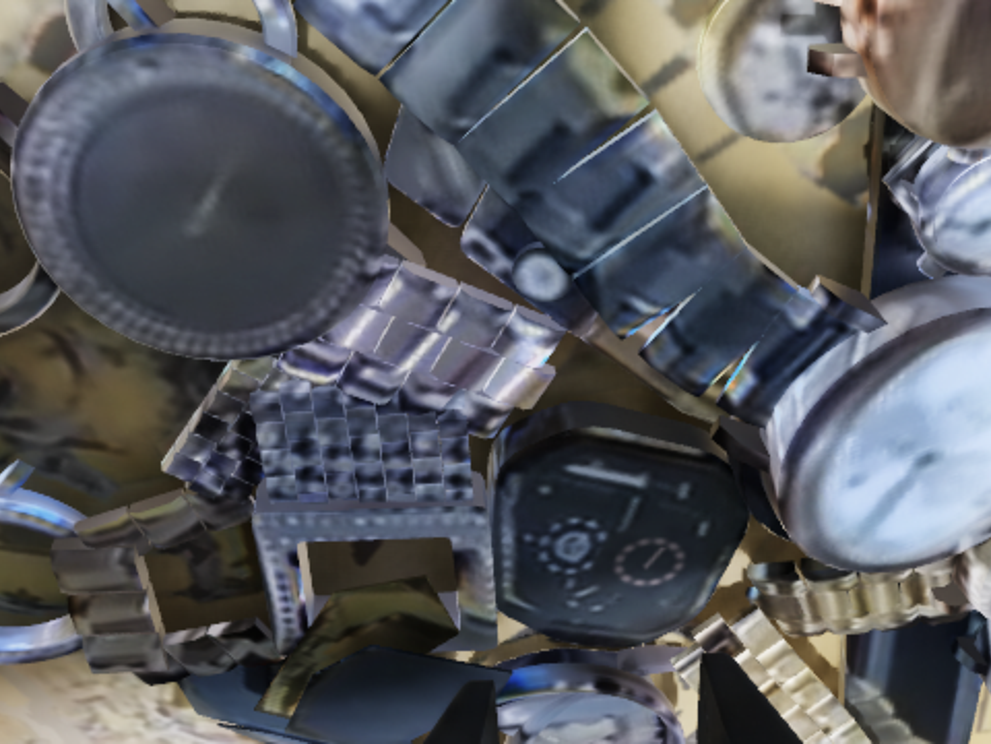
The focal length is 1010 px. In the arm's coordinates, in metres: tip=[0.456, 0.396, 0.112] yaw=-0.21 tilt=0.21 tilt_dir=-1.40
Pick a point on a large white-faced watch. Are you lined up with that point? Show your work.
Large white-faced watch: at (977, 387)
Where the gripper would land: (561, 392)
Gap right in the picture ≈ 0.055 m
Gap up in the picture ≈ 0.013 m
Picture right, in the arm's axes = (cos(yaw), sin(yaw)) = (cos(-0.21), sin(-0.21)) = (0.978, -0.208)
Picture up, in the arm's axes = (-sin(yaw), cos(yaw)) = (0.208, 0.978)
Move = gap right × picture right + gap up × picture up = 0.055 × (0.978, -0.208) + 0.013 × (0.208, 0.978) = (0.056, 0.001) m
Goal = tip + move = (0.456, 0.396) + (0.056, 0.001) = (0.512, 0.397) m
Distance to move = √(0.056² + 0.001²) = 0.056 m
Lined up (within 0.02 m)? 0.056 ≥ 0.02, so no
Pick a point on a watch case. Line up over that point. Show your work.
Watch case: at (46, 521)
Where the gripper would land: (561, 392)
Gap right in the picture ≈ -0.079 m
Gap up in the picture ≈ -0.015 m
Picture right, in the arm's axes = (cos(yaw), sin(yaw)) = (cos(-0.21), sin(-0.21)) = (0.978, -0.208)
Picture up, in the arm's axes = (-sin(yaw), cos(yaw)) = (0.208, 0.978)
Move = gap right × picture right + gap up × picture up = -0.079 × (0.978, -0.208) + (-0.015) × (0.208, 0.978) = (-0.080, 0.002) m
Goal = tip + move = (0.456, 0.396) + (-0.080, 0.002) = (0.376, 0.398) m
Distance to move = √((-0.080)² + 0.002²) = 0.080 m
Lined up already (within 0.02 m)? 0.080 ≥ 0.02, so no
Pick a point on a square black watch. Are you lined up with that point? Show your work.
Square black watch: at (649, 494)
Where the gripper would land: (561, 392)
Gap right in the picture ≈ 0.013 m
Gap up in the picture ≈ -0.016 m
Picture right, in the arm's axes = (cos(yaw), sin(yaw)) = (cos(-0.21), sin(-0.21)) = (0.978, -0.208)
Picture up, in the arm's axes = (-sin(yaw), cos(yaw)) = (0.208, 0.978)
Move = gap right × picture right + gap up × picture up = 0.013 × (0.978, -0.208) + (-0.016) × (0.208, 0.978) = (0.009, -0.018) m
Goal = tip + move = (0.456, 0.396) + (0.009, -0.018) = (0.465, 0.378) m
Distance to move = √(0.009² + (-0.018)²) = 0.02012 m
Lined up (within 0.02 m)? 0.02012 ≥ 0.02, so no
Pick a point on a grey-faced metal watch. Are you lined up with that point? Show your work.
Grey-faced metal watch: at (133, 201)
Where the gripper would land: (561, 392)
Gap right in the picture ≈ -0.050 m
Gap up in the picture ≈ 0.041 m
Picture right, in the arm's axes = (cos(yaw), sin(yaw)) = (cos(-0.21), sin(-0.21)) = (0.978, -0.208)
Picture up, in the arm's axes = (-sin(yaw), cos(yaw)) = (0.208, 0.978)
Move = gap right × picture right + gap up × picture up = -0.050 × (0.978, -0.208) + 0.041 × (0.208, 0.978) = (-0.040, 0.050) m
Goal = tip + move = (0.456, 0.396) + (-0.040, 0.050) = (0.416, 0.446) m
Distance to move = √((-0.040)² + 0.050²) = 0.064 m
Lined up (within 0.02 m)? 0.064 ≥ 0.02, so no
